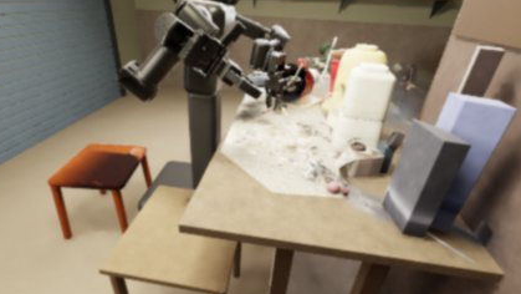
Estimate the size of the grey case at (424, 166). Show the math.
Real span ≈ 26.2 cm
Opposite edges: (396, 225), (443, 129)
Apparent span = √((443 − 396)² + (225 − 129)²) = 107 px
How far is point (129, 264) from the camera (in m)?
0.84
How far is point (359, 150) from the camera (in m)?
0.88
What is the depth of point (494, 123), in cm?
54.0
